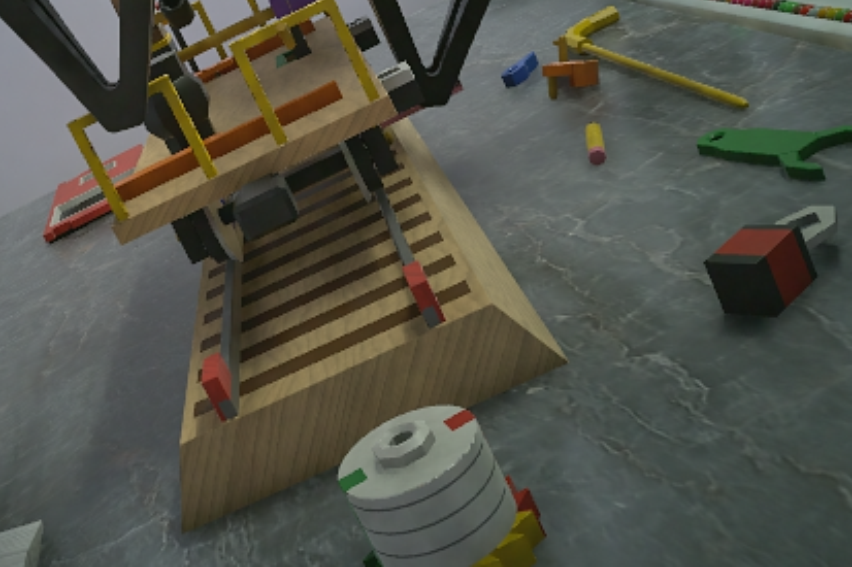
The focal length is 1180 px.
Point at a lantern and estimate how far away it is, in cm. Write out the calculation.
Pixel: (782, 264)
Edge pixels: (766, 224), (790, 303)
Apparent size = √((790 - 766)² + (303 - 224)²) = 83 px
True size ≈ 2.4 cm
Depth = focal length · true size / apparent size = 1180 · 2.4 / 83 = 34.1 cm
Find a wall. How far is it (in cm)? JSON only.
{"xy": [69, 198], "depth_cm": 98.6}
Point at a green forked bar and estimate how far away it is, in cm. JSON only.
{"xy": [721, 143], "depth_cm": 46.0}
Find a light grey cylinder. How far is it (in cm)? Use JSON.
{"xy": [390, 485], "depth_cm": 28.4}
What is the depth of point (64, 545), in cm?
41.6
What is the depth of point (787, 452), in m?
0.282
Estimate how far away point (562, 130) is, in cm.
58.0
